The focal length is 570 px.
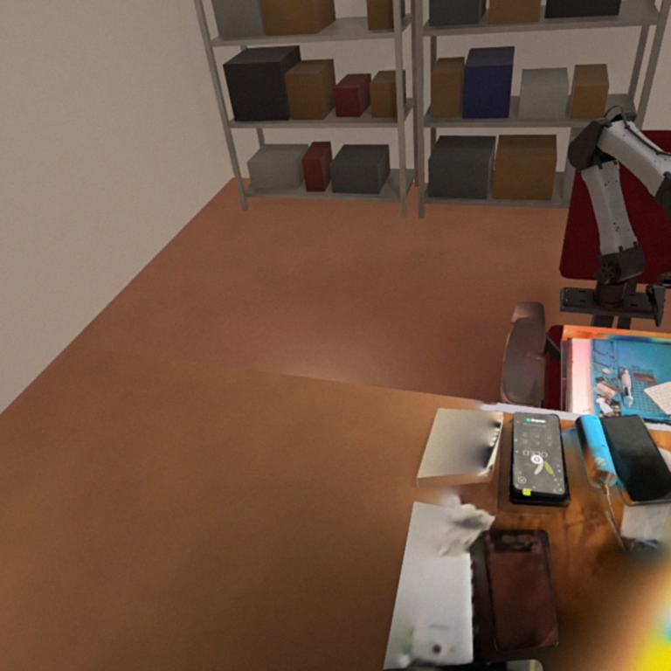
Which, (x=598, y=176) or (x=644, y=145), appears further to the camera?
(x=598, y=176)

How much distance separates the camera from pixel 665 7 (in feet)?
7.477

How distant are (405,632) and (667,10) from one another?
2610 mm

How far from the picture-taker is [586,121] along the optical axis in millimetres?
2645

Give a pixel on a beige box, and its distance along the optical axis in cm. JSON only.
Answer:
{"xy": [465, 438], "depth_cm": 94.5}

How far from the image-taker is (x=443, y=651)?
28.26 inches

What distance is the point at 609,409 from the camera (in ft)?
3.666

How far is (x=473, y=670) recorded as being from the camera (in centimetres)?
68.2

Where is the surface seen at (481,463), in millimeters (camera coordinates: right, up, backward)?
(233, -204, -902)

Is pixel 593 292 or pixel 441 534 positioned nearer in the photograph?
pixel 441 534

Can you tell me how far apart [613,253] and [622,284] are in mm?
93

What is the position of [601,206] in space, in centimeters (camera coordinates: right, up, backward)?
(58.7, 28.4, -125.0)

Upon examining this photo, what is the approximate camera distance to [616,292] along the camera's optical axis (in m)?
1.306

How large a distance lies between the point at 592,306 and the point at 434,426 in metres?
0.616

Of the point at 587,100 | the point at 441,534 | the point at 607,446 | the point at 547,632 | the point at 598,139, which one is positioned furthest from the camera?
the point at 587,100

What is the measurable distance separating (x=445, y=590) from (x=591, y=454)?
1.036 ft

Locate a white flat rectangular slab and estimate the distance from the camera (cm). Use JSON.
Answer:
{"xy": [447, 619], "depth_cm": 74.8}

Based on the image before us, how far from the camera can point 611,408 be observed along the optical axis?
111.9 cm

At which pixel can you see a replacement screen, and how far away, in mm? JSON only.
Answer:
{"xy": [535, 432], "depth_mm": 949}

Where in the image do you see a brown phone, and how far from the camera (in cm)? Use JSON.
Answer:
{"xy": [517, 606], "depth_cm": 74.4}

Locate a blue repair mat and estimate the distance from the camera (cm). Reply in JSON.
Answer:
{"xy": [658, 363], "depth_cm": 120.4}

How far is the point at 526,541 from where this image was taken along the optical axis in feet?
2.669
